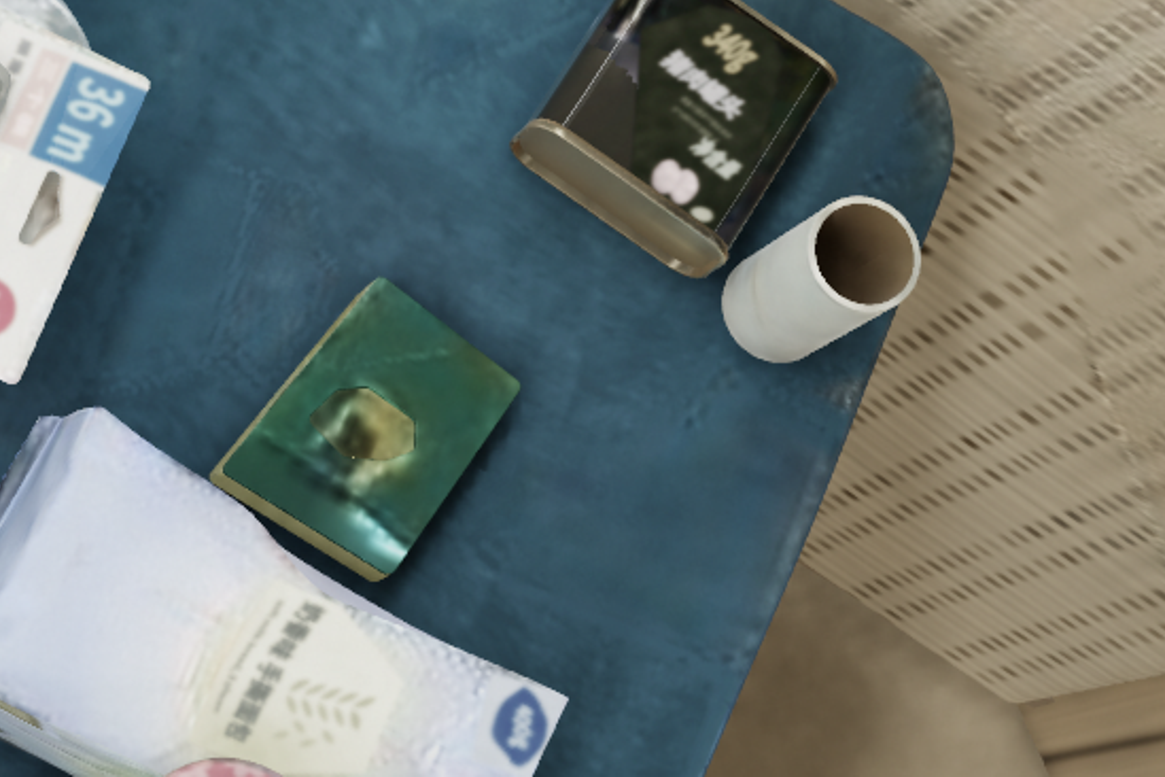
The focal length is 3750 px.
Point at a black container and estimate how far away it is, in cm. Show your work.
Position in the image: (654, 71)
Edge pixels: (604, 222), (746, 6)
Apparent size = √((746 - 604)² + (222 - 6)²) = 258 px
True size ≈ 10.4 cm
Depth = focal length · true size / apparent size = 3750 · 10.4 / 258 = 151.2 cm
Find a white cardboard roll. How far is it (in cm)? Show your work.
Position in the image: (828, 249)
Edge pixels: (789, 231), (852, 329)
Apparent size = √((852 - 789)² + (329 - 231)²) = 117 px
True size ≈ 4.4 cm
Depth = focal length · true size / apparent size = 3750 · 4.4 / 117 = 141.0 cm
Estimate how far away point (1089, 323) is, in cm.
170.0
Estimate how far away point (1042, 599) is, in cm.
201.8
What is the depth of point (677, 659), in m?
1.458
